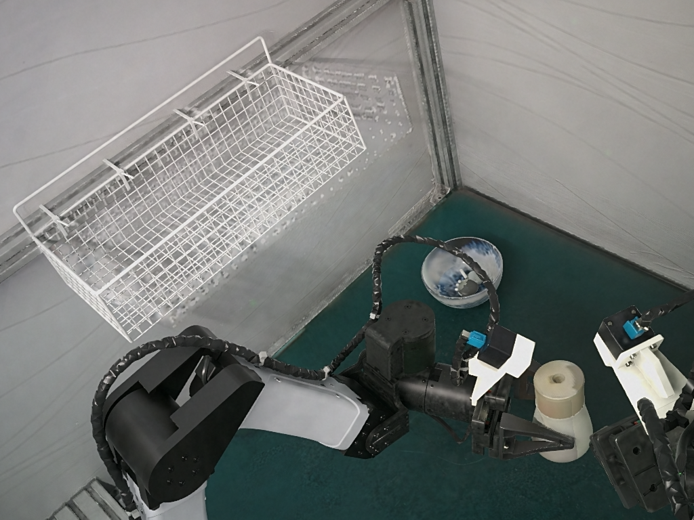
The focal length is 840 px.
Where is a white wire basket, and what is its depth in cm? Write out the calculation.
Location: (63, 267)
Opposite edges: (65, 281), (308, 79)
Span in the image = sqrt((308 - 65)^2 + (281 - 79)^2) = 316 px
Physical span: about 36.2 cm
Distance from the camera = focal length * physical span / span in the image = 840 * 36.2 / 316 = 96.2 cm
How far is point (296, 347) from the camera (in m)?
1.241
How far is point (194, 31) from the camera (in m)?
0.970
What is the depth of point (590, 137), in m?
1.140
